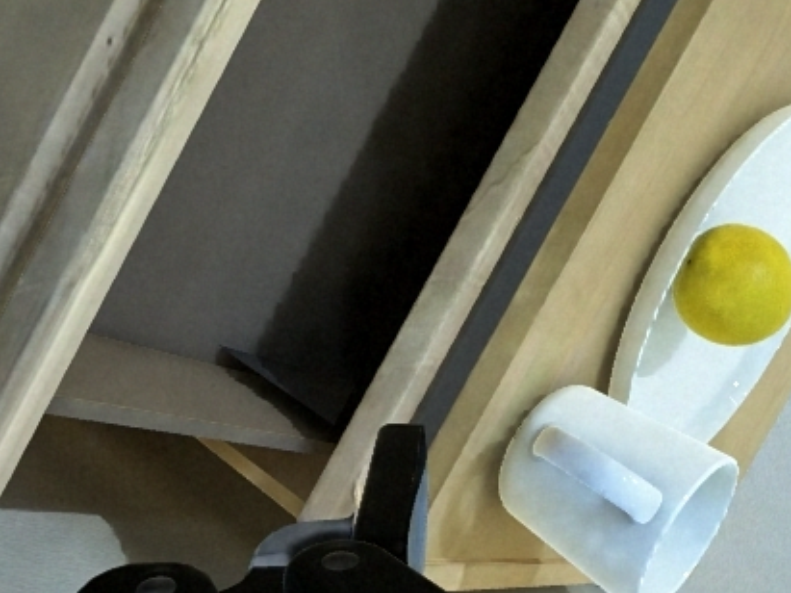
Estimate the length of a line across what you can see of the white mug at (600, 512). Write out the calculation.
Real size ~ 8.3 cm
Endpoints: (574, 565), (648, 416)
Size in the image = sqrt((648 - 574)**2 + (565 - 416)**2) = 166 px
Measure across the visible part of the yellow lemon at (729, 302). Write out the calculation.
Real size ~ 6.6 cm
Endpoints: (710, 341), (765, 231)
Size in the image = sqrt((765 - 710)**2 + (341 - 231)**2) = 123 px
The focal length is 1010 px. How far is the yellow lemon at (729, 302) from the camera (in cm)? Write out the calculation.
Depth = focal length * real size / size in the image = 1010 * 6.6 / 123 = 54.2 cm
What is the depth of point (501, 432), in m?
0.517
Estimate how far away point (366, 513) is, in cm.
12.6
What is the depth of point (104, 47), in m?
0.359
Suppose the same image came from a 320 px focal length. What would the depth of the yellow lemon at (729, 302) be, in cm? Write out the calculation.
Depth = focal length * real size / size in the image = 320 * 6.6 / 123 = 17.2 cm
